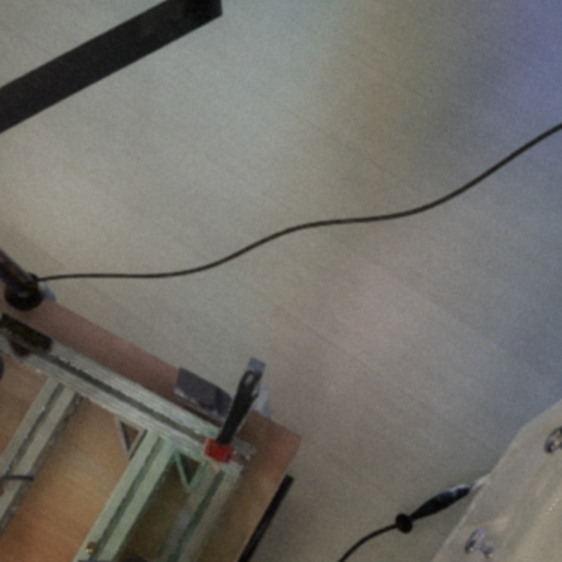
Identify whichever of the point at <121, 419> and the point at <139, 36> lies farther from the camera. Reply in plain English.
Of the point at <121, 419> and the point at <139, 36>, the more remote from the camera is the point at <121, 419>.

How far from the camera would you say the point at <96, 65> is in centimetres? Reply in plain English.
The range from the camera to the point at <96, 65> is 73.3 cm.

Please compare the point at <525, 464> and the point at <271, 510> and say which is nearer to the camera. Reply in plain English.
Comparing how far the point at <525, 464> and the point at <271, 510> are from the camera, the nearer is the point at <525, 464>.

How far off is the point at <540, 496> from whoever took this picture in centimetres? Reply in plain English.
Relative to the camera, the point at <540, 496> sits at a depth of 85.9 cm.

Where along the depth axis is the point at <57, 76>, counting from the camera in centimetres? Reply in plain English.
The point at <57, 76> has a depth from the camera of 72.4 cm.

